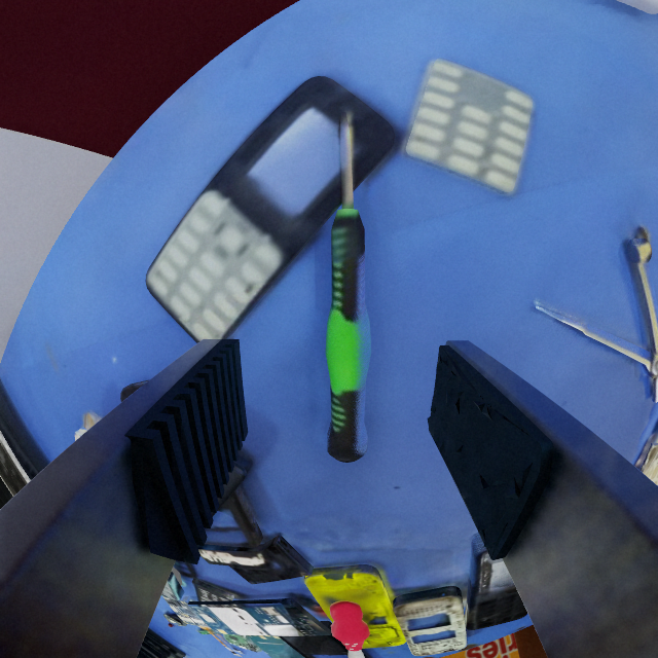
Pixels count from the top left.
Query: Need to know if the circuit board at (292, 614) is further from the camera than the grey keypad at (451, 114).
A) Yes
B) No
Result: A) Yes
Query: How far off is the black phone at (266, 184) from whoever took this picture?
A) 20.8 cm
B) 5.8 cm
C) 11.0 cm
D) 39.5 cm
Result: C) 11.0 cm
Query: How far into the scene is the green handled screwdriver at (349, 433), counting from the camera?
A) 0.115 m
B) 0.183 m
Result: A) 0.115 m
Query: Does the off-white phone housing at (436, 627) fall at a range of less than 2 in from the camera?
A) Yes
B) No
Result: B) No
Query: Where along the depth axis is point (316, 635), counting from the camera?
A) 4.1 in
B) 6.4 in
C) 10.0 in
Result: B) 6.4 in
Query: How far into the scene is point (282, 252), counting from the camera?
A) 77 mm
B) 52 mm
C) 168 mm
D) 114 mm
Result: D) 114 mm
